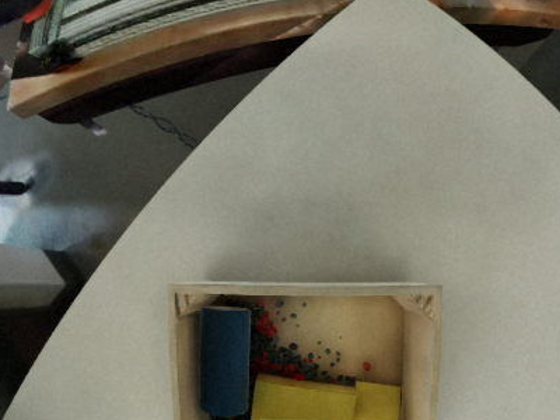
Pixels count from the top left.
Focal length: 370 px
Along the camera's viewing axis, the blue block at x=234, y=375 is 185 millimetres out.
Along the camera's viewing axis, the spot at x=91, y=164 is 1042 millimetres out.
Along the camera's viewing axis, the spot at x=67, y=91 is 306 millimetres out.
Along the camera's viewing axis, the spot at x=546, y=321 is 207 millimetres out.
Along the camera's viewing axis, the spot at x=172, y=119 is 1043 millimetres out.
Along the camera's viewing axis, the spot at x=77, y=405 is 223 millimetres out.
